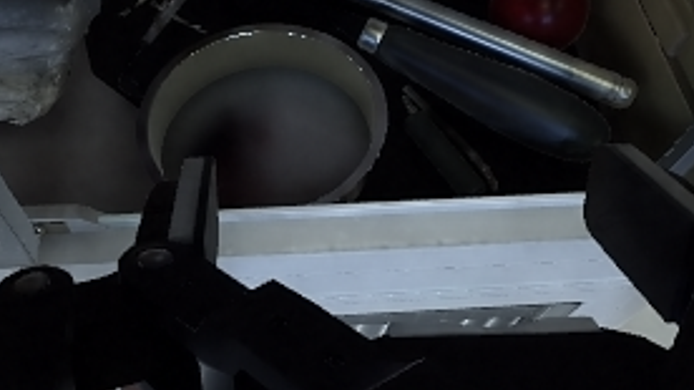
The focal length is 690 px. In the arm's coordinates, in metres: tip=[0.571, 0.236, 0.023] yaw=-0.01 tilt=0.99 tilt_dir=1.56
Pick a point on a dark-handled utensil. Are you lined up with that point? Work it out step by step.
Dark-handled utensil: pixel (551, 111)
Spot straight below the gripper: (351, 293)
Gap right in the picture ≈ 0.076 m
Gap up in the picture ≈ 0.055 m
Picture right, in the arm's axes = (cos(yaw), sin(yaw)) = (cos(-0.01), sin(-0.01)) = (1.000, -0.010)
Picture up, in the arm's axes = (-sin(yaw), cos(yaw)) = (0.010, 1.000)
Move = gap right * picture right + gap up * picture up = 0.076 * (1.000, -0.010) + 0.055 * (0.010, 1.000) = (0.077, 0.054) m
New position = tip + move = (0.571, 0.236) + (0.077, 0.054) = (0.648, 0.290) m
Distance to move = sqrt(0.077^2 + 0.054^2) = 0.094 m
Lined up (within 0.02 m)? 0.094 >= 0.02, so no
